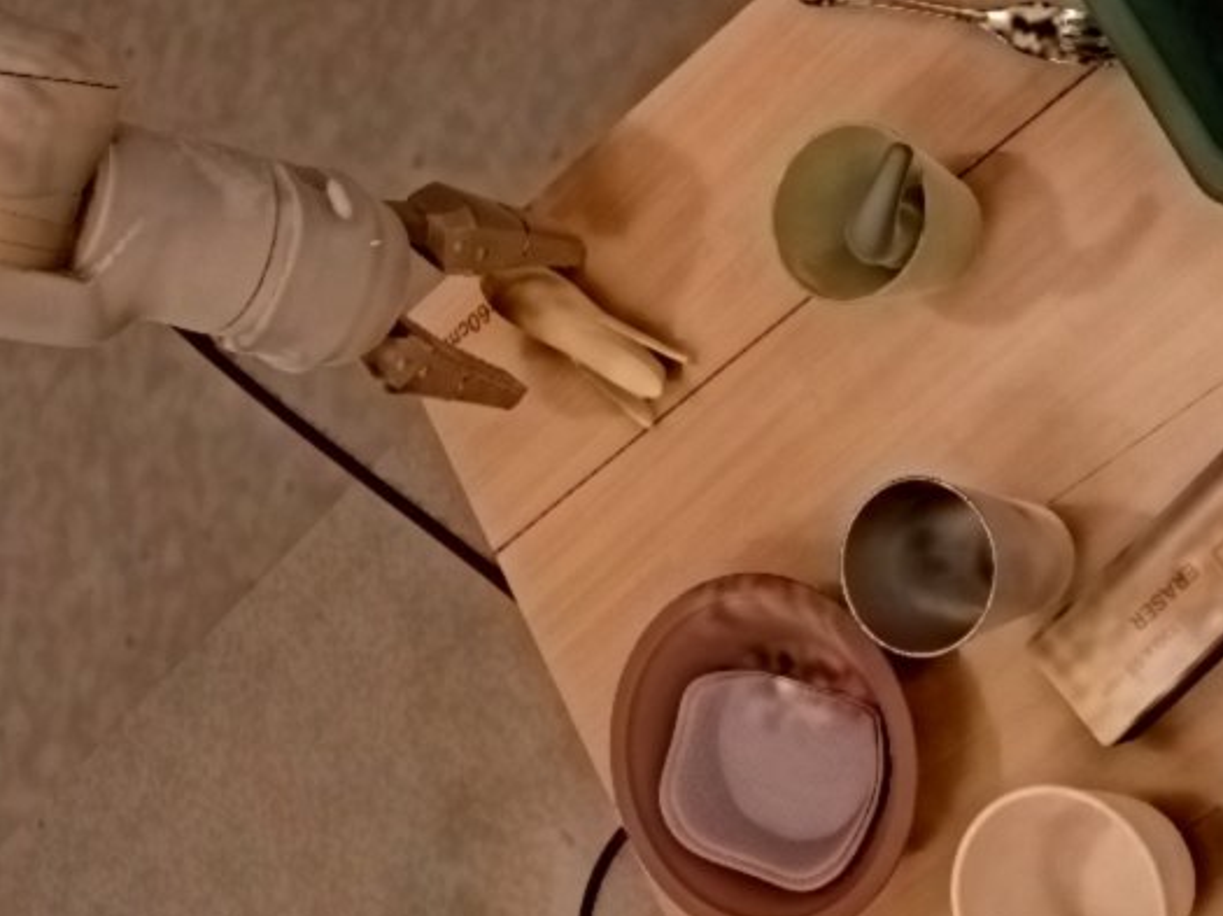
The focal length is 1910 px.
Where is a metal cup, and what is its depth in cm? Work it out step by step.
Position in the image: (909, 562)
Edges: (916, 475), (987, 633)
Size in pixels = √((987 - 916)² + (633 - 475)²) = 173 px
True size ≈ 6.9 cm
Depth = focal length · true size / size in pixels = 1910 · 6.9 / 173 = 76.2 cm
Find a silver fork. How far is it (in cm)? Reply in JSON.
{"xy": [1047, 38], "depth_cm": 85.7}
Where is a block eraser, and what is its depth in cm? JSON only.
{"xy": [1133, 625], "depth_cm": 78.7}
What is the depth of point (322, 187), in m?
0.840
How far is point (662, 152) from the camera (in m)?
0.967
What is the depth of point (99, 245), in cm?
76.1
